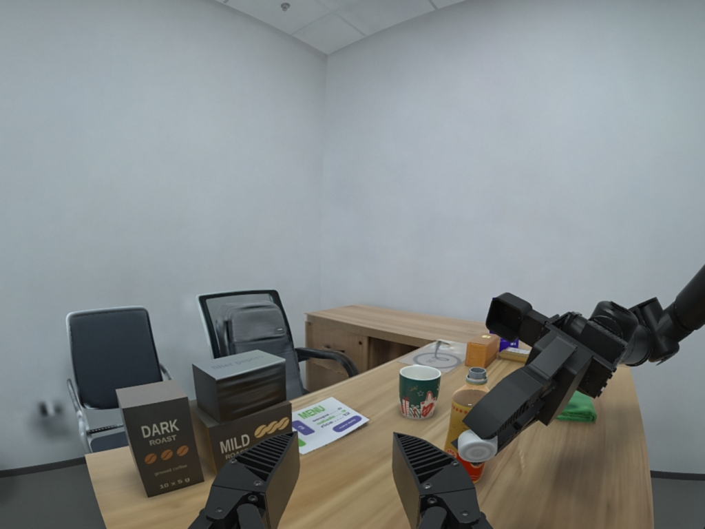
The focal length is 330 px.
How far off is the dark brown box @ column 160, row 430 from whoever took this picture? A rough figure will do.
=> The depth is 35 cm.
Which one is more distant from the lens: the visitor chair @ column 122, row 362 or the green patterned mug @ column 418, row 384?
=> The visitor chair is the farther one.
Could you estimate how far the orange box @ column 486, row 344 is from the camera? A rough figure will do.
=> The camera is 90 cm from the orange box @ column 486, row 344.
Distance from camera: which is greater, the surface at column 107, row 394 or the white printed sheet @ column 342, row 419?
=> Probably the surface at column 107, row 394.
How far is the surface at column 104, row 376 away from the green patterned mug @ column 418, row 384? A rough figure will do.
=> Around 124 cm.
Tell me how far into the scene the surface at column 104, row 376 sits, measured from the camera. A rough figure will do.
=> Depth: 102 cm.
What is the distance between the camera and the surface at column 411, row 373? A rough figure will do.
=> Around 70 cm.
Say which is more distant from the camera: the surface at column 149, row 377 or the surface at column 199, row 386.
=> the surface at column 149, row 377
